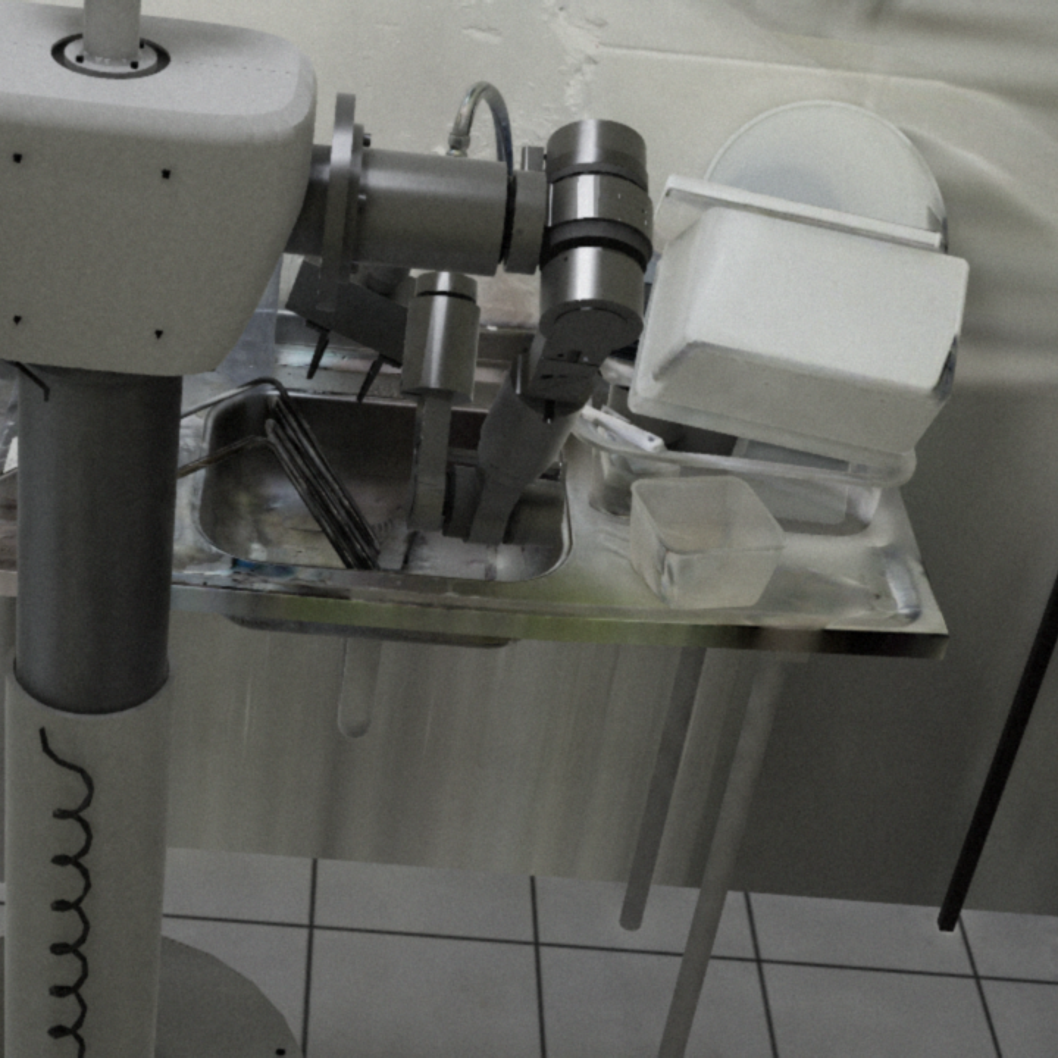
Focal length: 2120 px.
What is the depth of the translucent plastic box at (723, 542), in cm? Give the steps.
True span ≈ 17.0 cm
Edge pixels: (630, 542), (788, 542)
Span in the image = 788 − 630 = 158 px
Distance = focal length × true span / span in the image = 2120 × 17.0 / 158 = 228.1 cm
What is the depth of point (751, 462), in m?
2.29
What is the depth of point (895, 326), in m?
2.17
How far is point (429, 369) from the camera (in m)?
2.03
